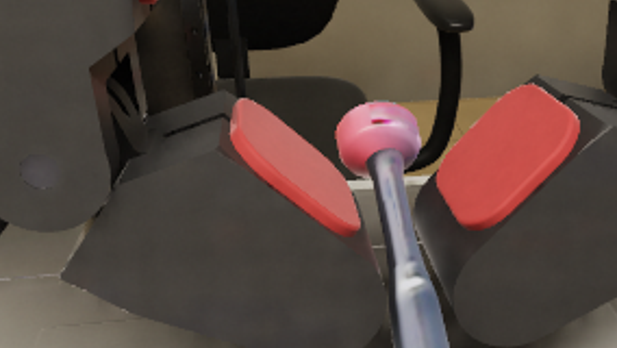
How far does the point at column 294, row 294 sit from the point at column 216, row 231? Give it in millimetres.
19 mm
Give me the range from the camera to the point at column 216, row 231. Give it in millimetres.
124 mm
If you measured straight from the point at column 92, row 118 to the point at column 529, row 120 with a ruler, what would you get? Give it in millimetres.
81 mm
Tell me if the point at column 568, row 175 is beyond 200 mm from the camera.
no
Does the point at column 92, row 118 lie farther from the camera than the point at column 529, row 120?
no
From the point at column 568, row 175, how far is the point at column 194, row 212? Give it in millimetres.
66 mm
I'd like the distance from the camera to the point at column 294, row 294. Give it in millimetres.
129 mm
